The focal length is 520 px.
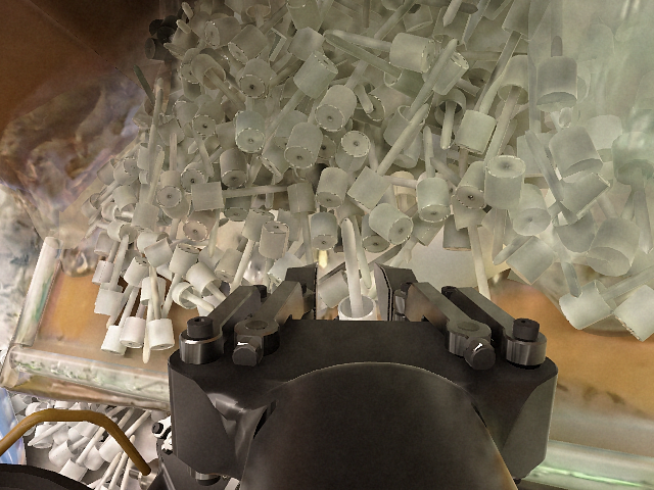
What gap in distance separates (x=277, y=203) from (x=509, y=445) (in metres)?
0.344

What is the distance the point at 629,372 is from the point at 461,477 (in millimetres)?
254

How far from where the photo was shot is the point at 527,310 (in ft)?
1.022

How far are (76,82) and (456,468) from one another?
1.803 feet

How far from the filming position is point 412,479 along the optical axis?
66 millimetres

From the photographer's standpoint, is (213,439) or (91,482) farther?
(91,482)

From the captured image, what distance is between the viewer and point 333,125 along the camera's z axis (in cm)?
31.0

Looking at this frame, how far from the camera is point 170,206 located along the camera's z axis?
0.392 meters

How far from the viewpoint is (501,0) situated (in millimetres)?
330

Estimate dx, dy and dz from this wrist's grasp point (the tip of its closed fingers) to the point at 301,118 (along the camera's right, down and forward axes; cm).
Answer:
(-2.5, -9.2, 9.9)

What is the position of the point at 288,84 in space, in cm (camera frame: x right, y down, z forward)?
(-2.7, -11.5, 37.2)

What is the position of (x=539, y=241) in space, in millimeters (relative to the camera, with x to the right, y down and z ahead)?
(117, -2, 285)

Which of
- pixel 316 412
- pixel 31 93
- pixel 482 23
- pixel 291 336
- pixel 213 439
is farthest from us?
pixel 31 93

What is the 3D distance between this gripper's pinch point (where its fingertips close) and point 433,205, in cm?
9.6

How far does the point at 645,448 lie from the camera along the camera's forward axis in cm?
25.9

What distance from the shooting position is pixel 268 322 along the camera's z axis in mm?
130

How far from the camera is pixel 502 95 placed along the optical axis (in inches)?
12.07

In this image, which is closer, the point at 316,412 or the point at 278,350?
the point at 316,412

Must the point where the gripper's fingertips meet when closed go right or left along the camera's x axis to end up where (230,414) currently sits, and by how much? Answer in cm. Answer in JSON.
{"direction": "left", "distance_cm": 2.9}

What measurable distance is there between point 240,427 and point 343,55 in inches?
13.38

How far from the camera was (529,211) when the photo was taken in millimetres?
265

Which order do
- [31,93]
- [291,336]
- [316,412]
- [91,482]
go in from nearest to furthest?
[316,412] → [291,336] → [31,93] → [91,482]

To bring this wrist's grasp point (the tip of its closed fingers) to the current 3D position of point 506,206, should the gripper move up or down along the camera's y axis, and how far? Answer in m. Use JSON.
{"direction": "up", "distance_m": 0.030}

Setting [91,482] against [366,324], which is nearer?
[366,324]

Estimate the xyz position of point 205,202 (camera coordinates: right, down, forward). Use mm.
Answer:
(-87, -30, 376)

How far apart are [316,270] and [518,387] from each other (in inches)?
4.08

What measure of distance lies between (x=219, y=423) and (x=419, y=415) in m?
0.049
